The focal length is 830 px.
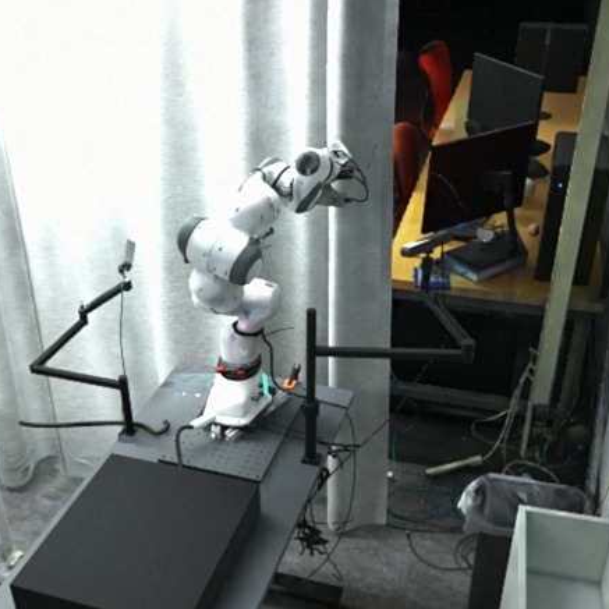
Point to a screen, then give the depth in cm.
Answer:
(495, 173), 340.0 cm

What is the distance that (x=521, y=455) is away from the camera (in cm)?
368.9

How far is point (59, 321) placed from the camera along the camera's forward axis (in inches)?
126.06

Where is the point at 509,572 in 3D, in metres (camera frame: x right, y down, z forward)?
(0.629, 0.822, 2.534)

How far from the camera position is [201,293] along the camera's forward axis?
2.029 meters

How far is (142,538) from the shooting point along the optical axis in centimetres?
190.1

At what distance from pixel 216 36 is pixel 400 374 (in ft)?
6.136

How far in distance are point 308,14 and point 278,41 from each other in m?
0.150

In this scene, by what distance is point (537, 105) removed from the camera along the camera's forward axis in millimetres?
4018

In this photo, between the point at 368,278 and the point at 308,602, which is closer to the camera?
the point at 368,278

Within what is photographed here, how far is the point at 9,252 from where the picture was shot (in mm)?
3221

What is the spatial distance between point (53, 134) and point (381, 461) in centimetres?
167.6

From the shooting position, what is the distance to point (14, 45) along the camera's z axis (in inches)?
106.95

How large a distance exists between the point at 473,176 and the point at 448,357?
1.511m

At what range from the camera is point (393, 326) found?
12.244ft

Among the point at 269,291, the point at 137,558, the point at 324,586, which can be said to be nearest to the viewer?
the point at 137,558

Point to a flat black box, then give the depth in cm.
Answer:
(166, 544), 188.6 cm

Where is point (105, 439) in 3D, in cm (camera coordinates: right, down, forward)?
(-84.4, 57.2, 346.0)

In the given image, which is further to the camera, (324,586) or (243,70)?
(324,586)
